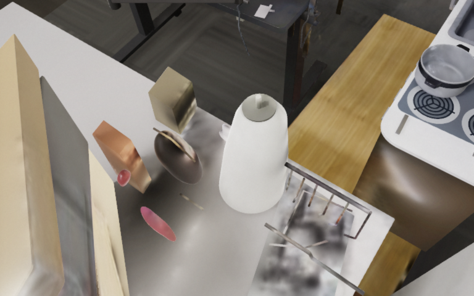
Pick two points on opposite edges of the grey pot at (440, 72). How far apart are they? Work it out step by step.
True size ≈ 13.4 cm
Opposite edges: (444, 43), (444, 98)
Size in the image = 98 − 43 = 55 px
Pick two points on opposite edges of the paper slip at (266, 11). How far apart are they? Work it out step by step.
True size ≈ 5.5 cm
Opposite edges: (256, 11), (274, 11)
Size in the image = 274 − 256 = 18 px
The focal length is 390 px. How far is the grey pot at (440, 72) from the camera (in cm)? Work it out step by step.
Depth = focal length × true size / size in the image = 390 × 13.4 / 55 = 95.0 cm
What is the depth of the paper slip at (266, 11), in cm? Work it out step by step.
Depth = focal length × true size / size in the image = 390 × 5.5 / 18 = 119.2 cm
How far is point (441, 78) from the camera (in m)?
0.937
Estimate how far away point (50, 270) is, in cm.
25.4
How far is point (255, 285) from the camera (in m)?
0.508
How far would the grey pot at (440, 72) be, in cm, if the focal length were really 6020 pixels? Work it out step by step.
Depth = focal length × true size / size in the image = 6020 × 13.4 / 55 = 1466.7 cm
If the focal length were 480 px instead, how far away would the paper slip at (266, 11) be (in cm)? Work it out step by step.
Depth = focal length × true size / size in the image = 480 × 5.5 / 18 = 146.7 cm
